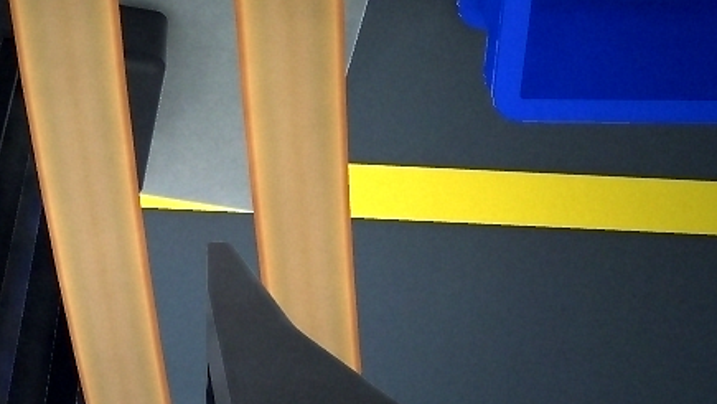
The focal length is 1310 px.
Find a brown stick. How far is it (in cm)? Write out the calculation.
Location: (96, 254)
Endpoints: (51, 245), (144, 231)
Size in the image = √((144 - 51)² + (245 - 231)²) = 94 px
Real size ≈ 1.8 cm
Depth = focal length · real size / size in the image = 1310 · 1.8 / 94 = 25.1 cm
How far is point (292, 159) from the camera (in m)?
0.23
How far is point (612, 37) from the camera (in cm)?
116.7
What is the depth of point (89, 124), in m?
0.23
